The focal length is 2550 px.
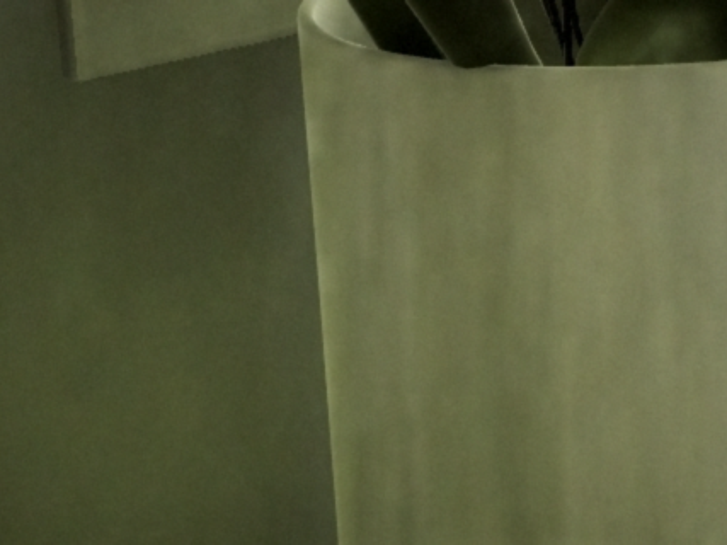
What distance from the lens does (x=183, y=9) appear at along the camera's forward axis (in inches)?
20.18

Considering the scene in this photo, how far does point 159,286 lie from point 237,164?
0.101 feet

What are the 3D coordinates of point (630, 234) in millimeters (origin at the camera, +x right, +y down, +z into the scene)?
(39, -6, 373)

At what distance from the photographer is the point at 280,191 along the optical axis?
0.544 m

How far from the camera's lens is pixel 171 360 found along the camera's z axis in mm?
535

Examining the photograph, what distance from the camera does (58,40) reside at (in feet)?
1.647

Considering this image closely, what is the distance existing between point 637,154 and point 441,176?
32mm

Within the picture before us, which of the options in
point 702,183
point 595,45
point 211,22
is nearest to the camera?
point 702,183

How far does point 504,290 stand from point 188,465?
17.5cm

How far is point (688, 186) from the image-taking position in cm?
37.0

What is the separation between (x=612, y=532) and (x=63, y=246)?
16.4cm

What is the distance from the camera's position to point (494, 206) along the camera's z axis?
1.247 ft

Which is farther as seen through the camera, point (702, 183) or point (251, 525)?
point (251, 525)

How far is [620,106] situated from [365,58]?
0.044 metres

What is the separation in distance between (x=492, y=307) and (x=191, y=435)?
0.169 meters

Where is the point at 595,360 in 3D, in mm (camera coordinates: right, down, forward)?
(35, 13, 381)

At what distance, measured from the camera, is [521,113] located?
0.373m

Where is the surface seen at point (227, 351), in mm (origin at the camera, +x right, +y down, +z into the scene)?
(-29, 17, 544)

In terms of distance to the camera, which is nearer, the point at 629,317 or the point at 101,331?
the point at 629,317

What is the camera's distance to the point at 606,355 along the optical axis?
38.0cm

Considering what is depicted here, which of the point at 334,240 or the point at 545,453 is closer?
the point at 545,453

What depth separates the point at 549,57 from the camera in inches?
19.06

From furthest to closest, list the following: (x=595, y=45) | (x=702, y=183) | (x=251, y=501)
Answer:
(x=251, y=501) → (x=595, y=45) → (x=702, y=183)
